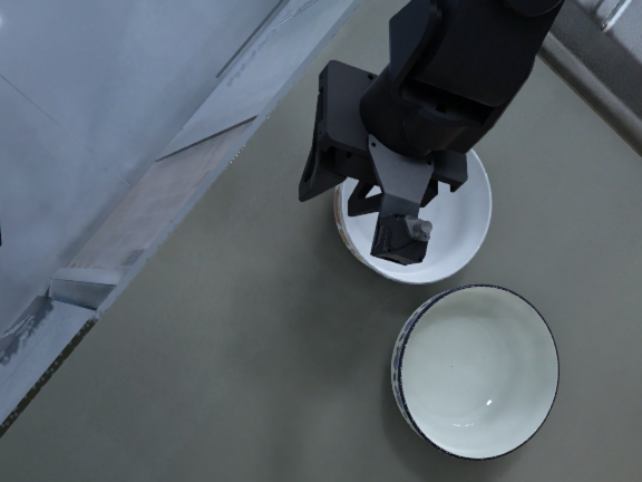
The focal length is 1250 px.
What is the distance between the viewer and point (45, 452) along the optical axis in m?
1.047

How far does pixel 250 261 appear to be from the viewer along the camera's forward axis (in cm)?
110.4

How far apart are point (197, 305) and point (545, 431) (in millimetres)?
357

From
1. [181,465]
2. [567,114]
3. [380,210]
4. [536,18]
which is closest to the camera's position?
[536,18]

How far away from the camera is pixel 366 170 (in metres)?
0.791

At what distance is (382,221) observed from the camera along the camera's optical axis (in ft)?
2.469

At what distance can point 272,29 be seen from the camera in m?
1.830

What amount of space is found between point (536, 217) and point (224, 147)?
35.8 centimetres

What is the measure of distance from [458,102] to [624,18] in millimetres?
533

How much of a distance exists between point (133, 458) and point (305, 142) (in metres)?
0.315

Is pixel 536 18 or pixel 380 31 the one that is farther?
pixel 380 31

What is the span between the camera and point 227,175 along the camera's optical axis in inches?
43.29

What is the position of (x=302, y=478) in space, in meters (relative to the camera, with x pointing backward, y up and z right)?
(-1.115, -0.211, -0.016)

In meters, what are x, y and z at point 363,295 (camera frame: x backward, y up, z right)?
(-1.136, -0.049, 0.039)

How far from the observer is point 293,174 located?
3.668 ft

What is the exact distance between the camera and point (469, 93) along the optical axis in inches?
28.99
